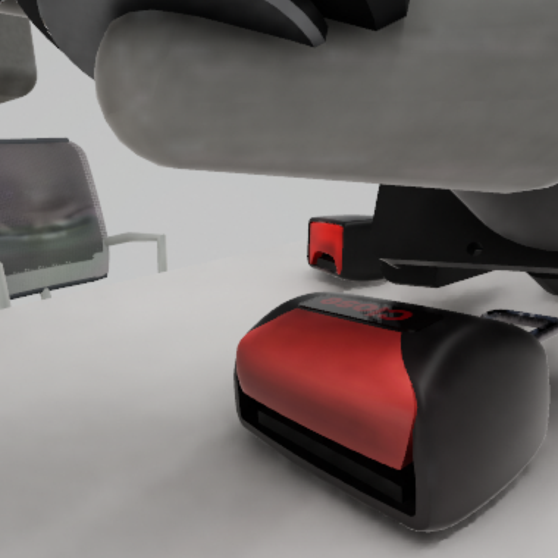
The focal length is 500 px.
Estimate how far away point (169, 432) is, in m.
0.122
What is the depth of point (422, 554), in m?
0.077
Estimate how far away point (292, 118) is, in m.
0.064
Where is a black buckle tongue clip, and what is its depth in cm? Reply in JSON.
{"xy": [366, 426], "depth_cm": 8.1}
